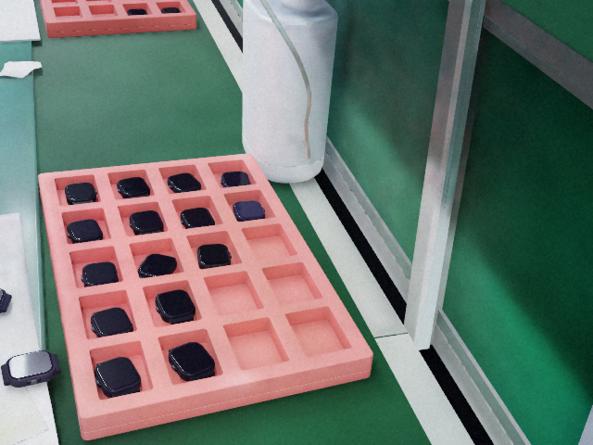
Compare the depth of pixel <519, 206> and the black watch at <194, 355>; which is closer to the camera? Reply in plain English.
Looks like pixel <519, 206>.
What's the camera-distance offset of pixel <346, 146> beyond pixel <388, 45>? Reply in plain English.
Pixel <346, 146> is farther by 0.204 m.
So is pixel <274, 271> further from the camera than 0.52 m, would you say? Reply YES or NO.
YES
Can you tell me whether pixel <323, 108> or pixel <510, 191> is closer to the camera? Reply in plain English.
Pixel <510, 191> is nearer the lens.
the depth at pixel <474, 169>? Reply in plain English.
Estimated at 0.886 m.
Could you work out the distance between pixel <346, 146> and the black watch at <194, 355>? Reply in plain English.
~0.483 m
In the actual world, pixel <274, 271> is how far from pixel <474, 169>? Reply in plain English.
About 0.326 m apart.
